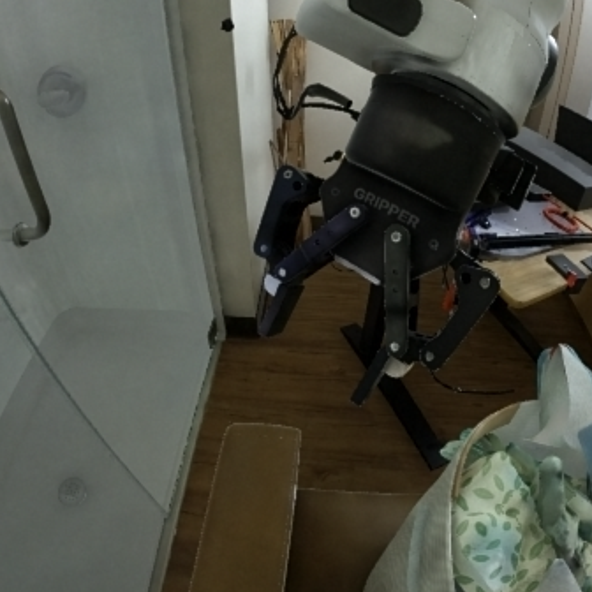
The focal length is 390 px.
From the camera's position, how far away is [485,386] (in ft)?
4.627

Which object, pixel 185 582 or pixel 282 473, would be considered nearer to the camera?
pixel 282 473

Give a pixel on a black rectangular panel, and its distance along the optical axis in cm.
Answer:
[582,136], 105.5 cm

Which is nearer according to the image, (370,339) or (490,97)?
(490,97)

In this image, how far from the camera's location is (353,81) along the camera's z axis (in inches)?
62.77

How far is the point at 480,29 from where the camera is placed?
0.135 metres

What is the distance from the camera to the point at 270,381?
1423mm

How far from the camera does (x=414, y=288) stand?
21.8 centimetres

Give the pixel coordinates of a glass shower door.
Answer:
(32, 90)

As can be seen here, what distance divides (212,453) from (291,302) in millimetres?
1108

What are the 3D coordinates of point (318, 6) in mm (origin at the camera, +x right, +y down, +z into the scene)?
(12, -126, 138)

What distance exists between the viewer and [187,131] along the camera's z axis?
1015 mm

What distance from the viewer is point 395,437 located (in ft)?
4.096

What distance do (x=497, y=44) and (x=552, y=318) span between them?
202.3 cm

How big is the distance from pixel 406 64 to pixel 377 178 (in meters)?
0.063

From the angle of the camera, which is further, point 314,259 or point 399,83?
point 314,259

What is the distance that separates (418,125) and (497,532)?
0.345 metres

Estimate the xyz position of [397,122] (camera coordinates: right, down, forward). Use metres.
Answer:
(0.047, -0.081, 0.165)

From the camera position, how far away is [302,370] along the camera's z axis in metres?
1.463
